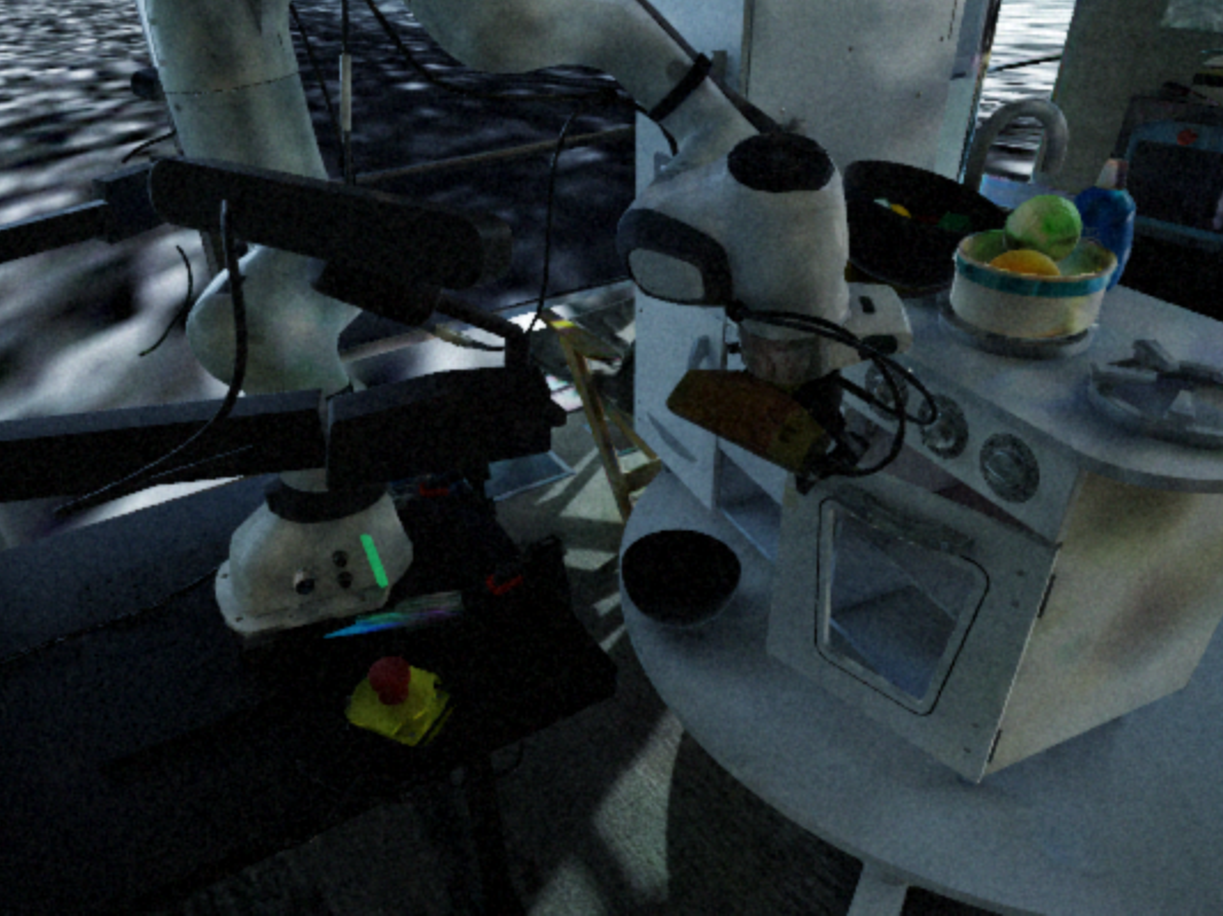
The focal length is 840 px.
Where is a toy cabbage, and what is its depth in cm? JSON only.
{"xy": [1047, 230], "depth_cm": 72.2}
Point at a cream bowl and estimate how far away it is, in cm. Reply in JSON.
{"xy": [980, 290], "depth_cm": 72.5}
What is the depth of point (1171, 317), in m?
0.810
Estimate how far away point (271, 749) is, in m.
0.831
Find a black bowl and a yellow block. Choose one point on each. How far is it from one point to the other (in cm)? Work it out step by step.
Black bowl: pixel (664, 586), depth ≈ 118.5 cm
Yellow block: pixel (404, 701), depth ≈ 80.6 cm
Difference across the image ≈ 29.8 cm
Depth difference = 118.5 − 80.6 = 37.9 cm
Distance = √(difference across the image² + depth difference²) = √(29.8² + 37.9²) = 48.2 cm
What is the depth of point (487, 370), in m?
0.447
